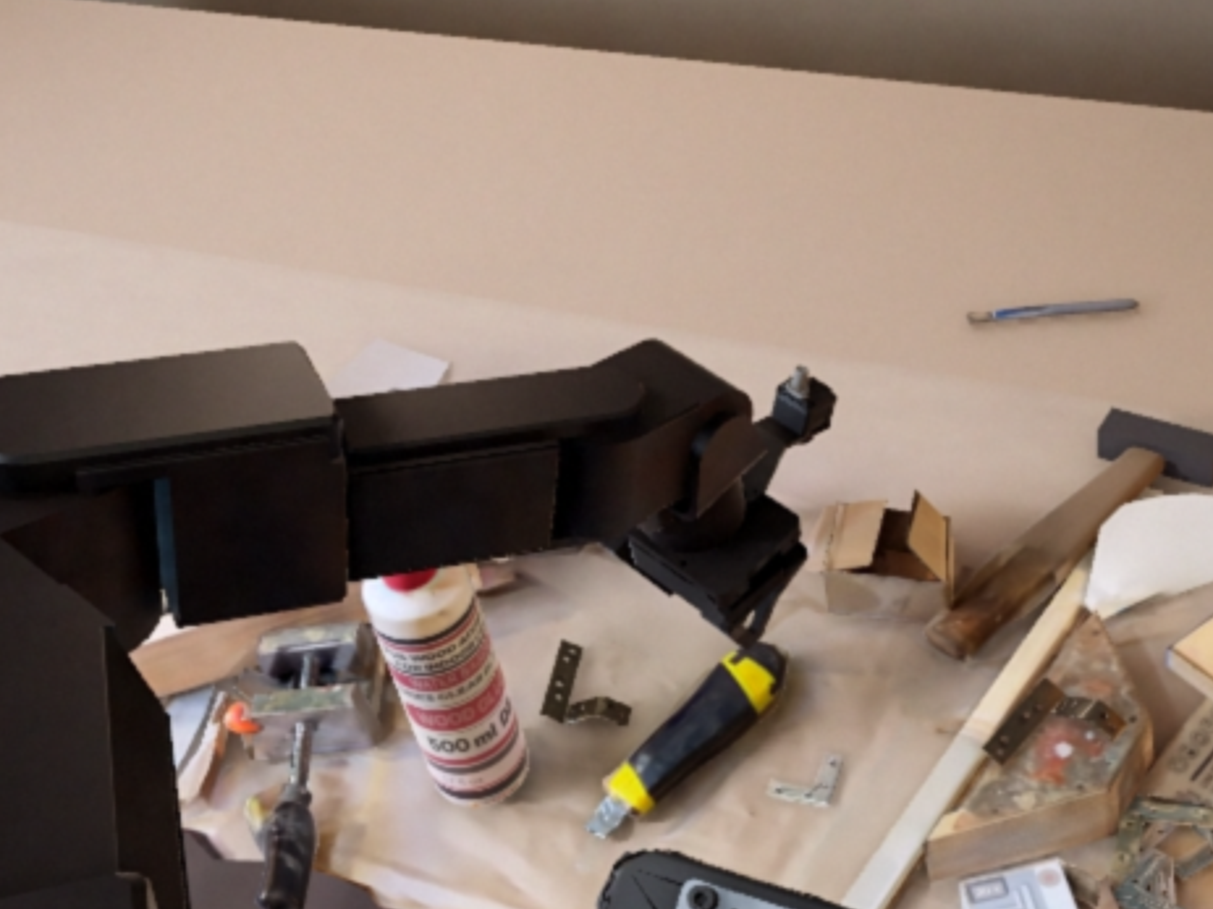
**How far away from the viewer does the grey clamp at 305,705 sit?**
1.23m

**Edge to edge, how wide is the white glue bottle at 417,637?**
0.06m

**From the camera, how far is the grey bent bracket at 554,708?**
1.24m

